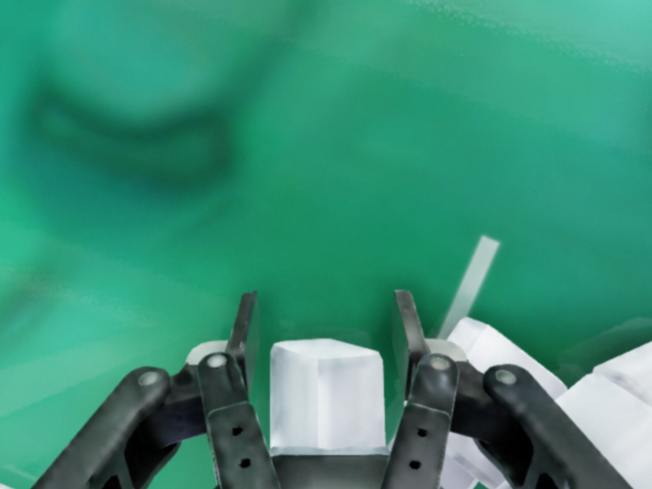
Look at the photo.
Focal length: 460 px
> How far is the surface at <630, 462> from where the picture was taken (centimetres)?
12.6 centimetres
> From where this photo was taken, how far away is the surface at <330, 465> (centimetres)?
11.0 centimetres
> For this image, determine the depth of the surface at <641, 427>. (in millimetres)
129 millimetres
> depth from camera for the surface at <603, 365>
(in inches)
7.1 inches
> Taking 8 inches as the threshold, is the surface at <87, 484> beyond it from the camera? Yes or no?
no
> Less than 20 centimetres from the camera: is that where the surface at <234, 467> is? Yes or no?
yes
